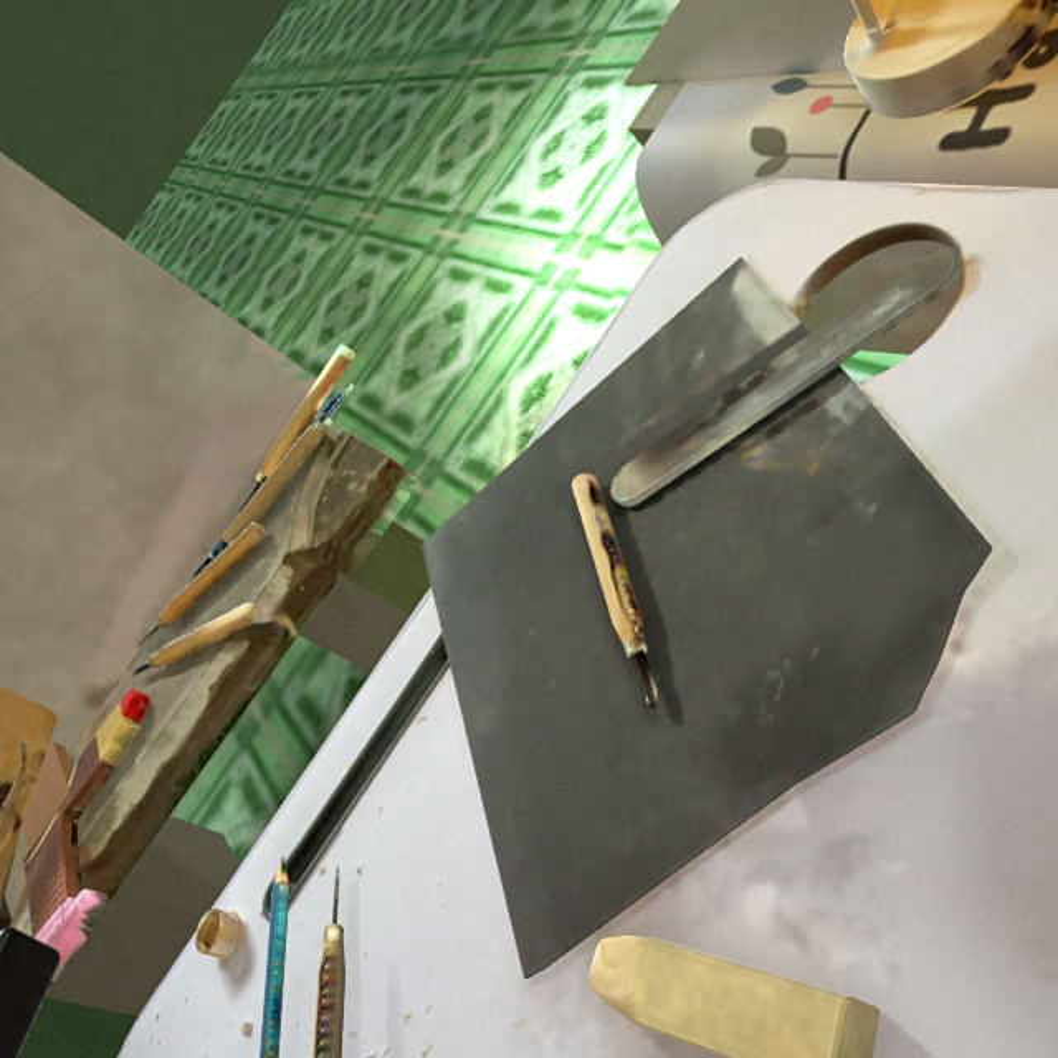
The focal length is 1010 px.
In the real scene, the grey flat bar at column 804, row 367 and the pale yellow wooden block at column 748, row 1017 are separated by 0.260m, point to point.
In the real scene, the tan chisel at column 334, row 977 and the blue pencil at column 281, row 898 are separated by 0.042m, point to point.
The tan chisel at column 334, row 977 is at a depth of 0.447m.
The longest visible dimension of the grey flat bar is 0.177m.
